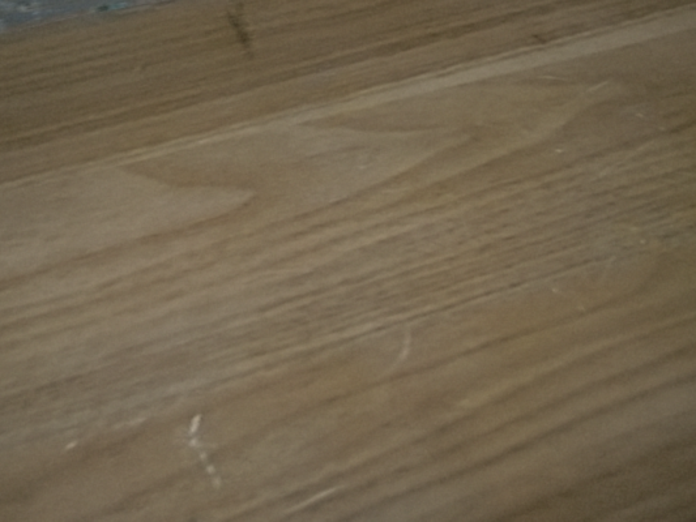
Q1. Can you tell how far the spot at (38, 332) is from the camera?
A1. around 9.2 in

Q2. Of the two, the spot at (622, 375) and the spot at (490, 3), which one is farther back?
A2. the spot at (490, 3)

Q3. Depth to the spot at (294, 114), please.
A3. around 11.2 in

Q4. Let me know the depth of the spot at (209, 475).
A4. around 8.5 in

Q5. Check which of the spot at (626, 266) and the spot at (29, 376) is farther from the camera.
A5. the spot at (626, 266)

